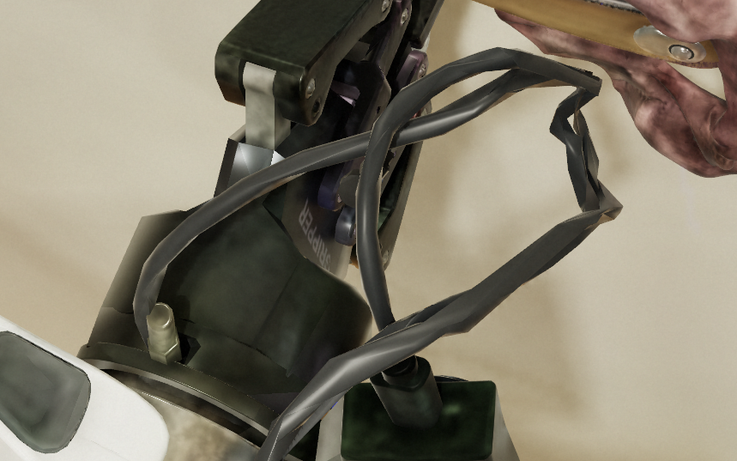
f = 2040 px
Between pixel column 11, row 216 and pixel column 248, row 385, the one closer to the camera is pixel column 248, row 385.
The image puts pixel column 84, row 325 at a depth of 1.385 m.
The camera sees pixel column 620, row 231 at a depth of 0.904 m.
